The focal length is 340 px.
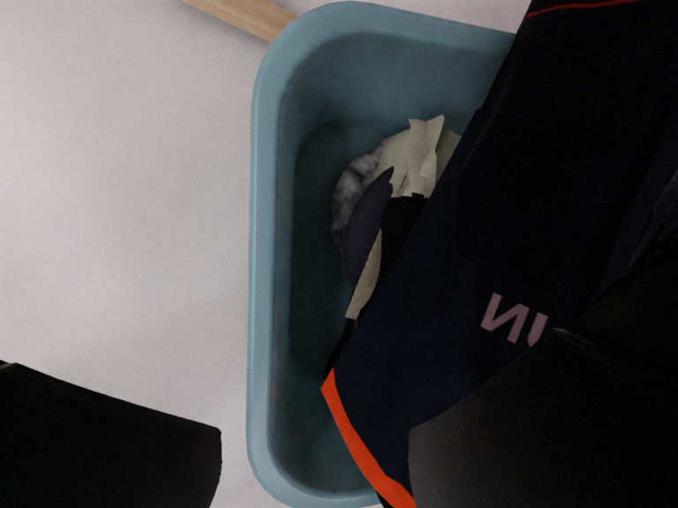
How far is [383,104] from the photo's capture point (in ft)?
0.65

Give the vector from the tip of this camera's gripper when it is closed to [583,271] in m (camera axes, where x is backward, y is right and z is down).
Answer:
(-0.033, 0.089, -0.034)

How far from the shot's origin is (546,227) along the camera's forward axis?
0.395ft

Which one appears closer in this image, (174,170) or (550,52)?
(550,52)

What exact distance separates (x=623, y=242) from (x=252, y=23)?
0.19m

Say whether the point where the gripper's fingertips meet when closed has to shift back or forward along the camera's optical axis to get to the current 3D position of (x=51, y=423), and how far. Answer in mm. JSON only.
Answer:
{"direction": "back", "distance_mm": 48}

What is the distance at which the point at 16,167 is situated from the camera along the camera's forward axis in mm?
185

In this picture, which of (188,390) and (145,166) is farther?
(188,390)

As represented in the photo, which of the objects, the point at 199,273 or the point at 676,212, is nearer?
the point at 676,212

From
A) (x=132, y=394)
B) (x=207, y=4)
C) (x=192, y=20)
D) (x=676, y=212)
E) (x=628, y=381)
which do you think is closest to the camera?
(x=628, y=381)

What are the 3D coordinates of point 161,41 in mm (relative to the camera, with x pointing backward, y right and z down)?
(-193, -100, -120)

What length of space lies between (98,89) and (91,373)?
0.17 metres

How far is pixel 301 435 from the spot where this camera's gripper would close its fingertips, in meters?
0.12

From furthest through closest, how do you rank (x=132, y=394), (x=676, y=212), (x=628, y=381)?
(x=132, y=394), (x=676, y=212), (x=628, y=381)

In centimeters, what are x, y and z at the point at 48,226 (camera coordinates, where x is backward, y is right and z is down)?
(-19.3, -16.4, -1.6)

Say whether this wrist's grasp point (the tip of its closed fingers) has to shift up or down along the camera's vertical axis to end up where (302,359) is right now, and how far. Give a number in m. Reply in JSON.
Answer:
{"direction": "down", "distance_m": 0.034}

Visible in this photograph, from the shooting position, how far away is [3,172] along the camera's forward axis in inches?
7.25

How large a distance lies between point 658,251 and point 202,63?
23.3 centimetres

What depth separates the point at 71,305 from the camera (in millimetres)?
203

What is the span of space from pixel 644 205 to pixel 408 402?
10.9 centimetres

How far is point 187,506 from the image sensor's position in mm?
68

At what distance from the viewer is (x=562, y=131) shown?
4.54 inches

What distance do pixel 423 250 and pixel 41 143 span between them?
0.21 meters

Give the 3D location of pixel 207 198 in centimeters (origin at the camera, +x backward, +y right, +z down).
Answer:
(-21.2, -8.1, -3.4)

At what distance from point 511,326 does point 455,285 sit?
0.085 ft

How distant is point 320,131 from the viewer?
0.718 ft

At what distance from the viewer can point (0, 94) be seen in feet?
0.59
